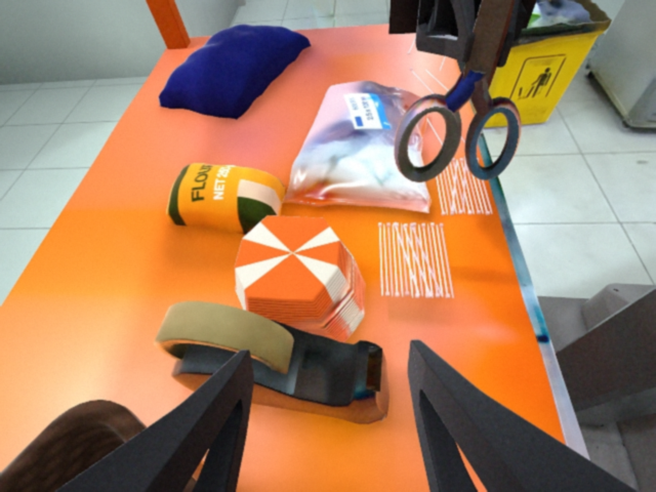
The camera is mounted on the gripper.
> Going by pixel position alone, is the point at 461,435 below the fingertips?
yes
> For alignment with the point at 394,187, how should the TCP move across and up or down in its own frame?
right 7.9 cm / down 3.6 cm
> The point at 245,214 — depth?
40.3 cm
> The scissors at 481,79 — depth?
19.4 cm
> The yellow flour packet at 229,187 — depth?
40.6 cm
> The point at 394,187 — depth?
41.8 cm
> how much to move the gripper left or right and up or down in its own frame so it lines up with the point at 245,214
left 10.0 cm / down 6.2 cm
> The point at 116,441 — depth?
20.8 cm
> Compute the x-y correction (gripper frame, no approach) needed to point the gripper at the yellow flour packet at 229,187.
left 12.1 cm / down 3.3 cm
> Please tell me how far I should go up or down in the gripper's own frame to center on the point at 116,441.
down 11.7 cm
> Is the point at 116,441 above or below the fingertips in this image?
below
